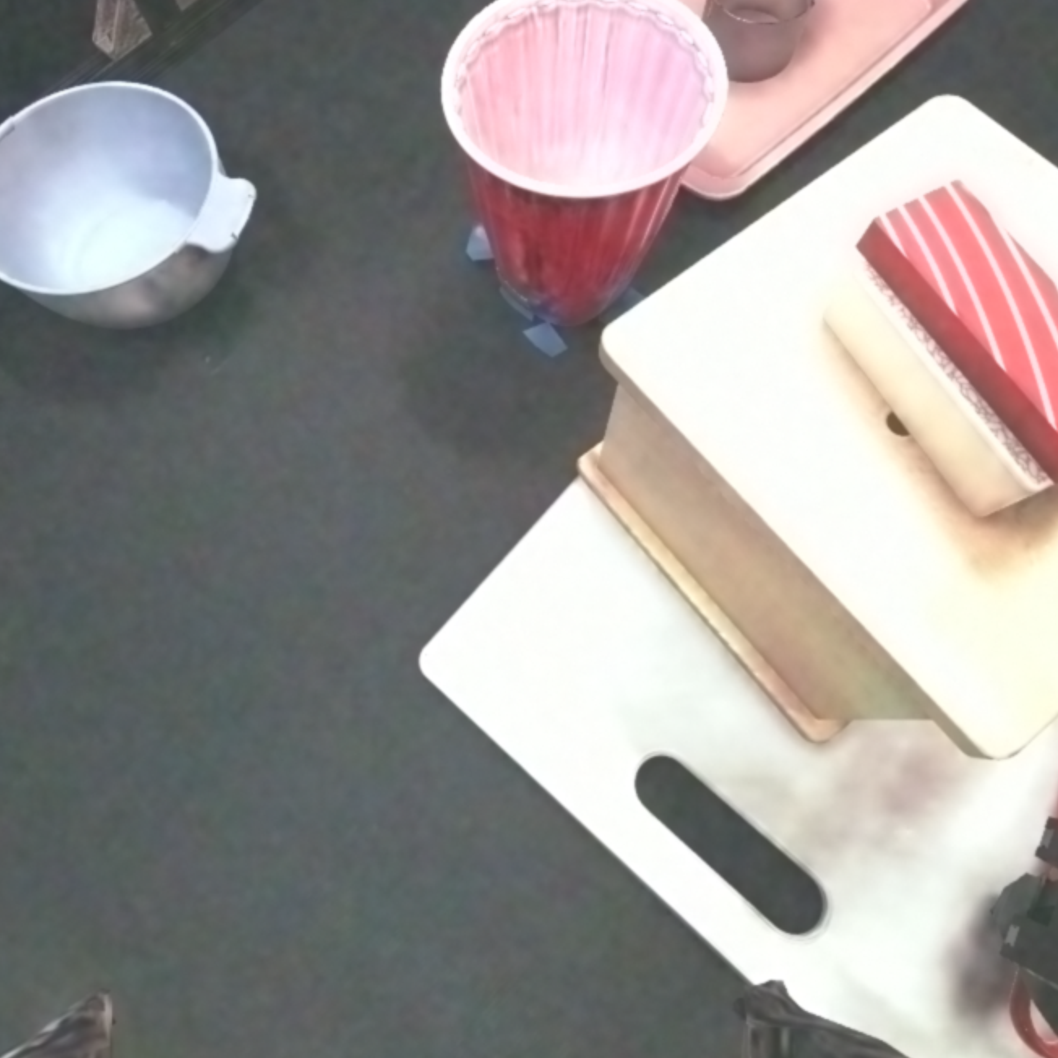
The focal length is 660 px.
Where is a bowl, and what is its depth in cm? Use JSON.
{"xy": [116, 164], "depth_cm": 35.1}
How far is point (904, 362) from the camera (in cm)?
17.0
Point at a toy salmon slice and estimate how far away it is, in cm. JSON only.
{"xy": [995, 296], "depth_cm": 15.5}
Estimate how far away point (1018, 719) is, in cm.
15.8
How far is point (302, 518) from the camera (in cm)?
30.5
